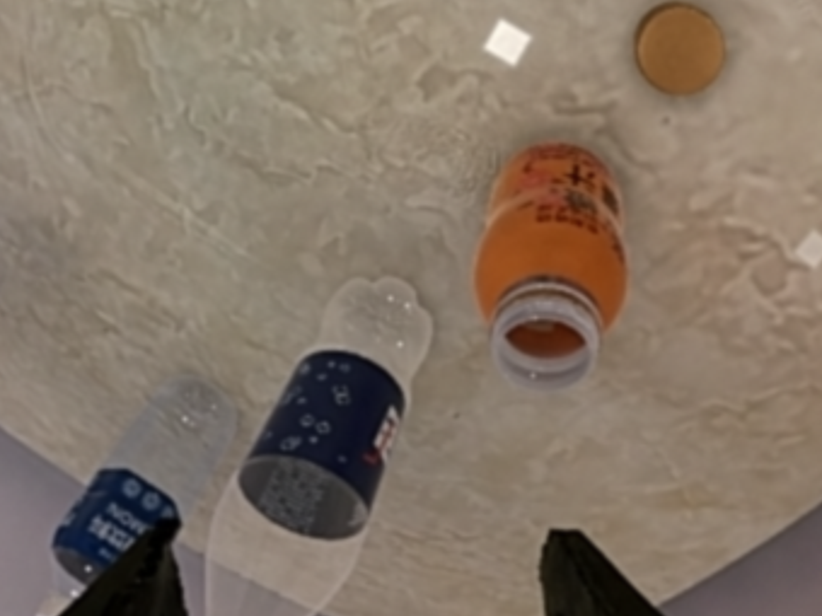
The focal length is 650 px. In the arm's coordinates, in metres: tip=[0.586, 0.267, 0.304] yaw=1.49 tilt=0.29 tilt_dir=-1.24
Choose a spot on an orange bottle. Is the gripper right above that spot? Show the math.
Orange bottle: at (542, 204)
Where the gripper would land: (509, 87)
Error right in the image ≈ 0.021 m
Error up in the image ≈ -0.020 m
Image right, in the arm's axes = (cos(yaw), sin(yaw)) = (cos(1.49), sin(1.49)) = (0.081, 0.997)
Image up, in the arm's axes = (-sin(yaw), cos(yaw)) = (-0.997, 0.081)
Move = error right × image right + error up × image up = 0.021 × (0.081, 0.997) + (-0.020) × (-0.997, 0.081) = (0.022, 0.019) m
New position = tip + move = (0.586, 0.267) + (0.022, 0.019) = (0.608, 0.286) m
Distance to move = √(0.022² + 0.019²) = 0.029 m
Lined up (within 0.02 m)? 0.029 ≥ 0.02, so no
